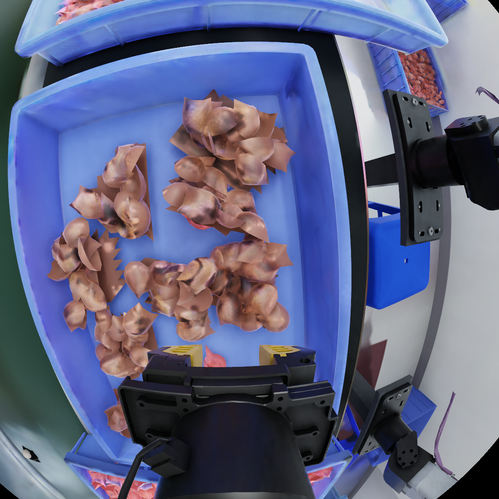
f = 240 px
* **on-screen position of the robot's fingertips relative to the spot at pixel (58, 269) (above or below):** below
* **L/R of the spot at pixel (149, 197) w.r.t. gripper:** left
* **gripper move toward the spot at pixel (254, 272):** right: 2 cm, up: 7 cm, forward: 1 cm
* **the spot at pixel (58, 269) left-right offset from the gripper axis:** left: 17 cm
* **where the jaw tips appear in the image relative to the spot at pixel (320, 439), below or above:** above
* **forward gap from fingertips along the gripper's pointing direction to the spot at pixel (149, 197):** 4 cm
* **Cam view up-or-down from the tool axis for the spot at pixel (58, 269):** up
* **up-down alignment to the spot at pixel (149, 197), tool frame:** up: 13 cm
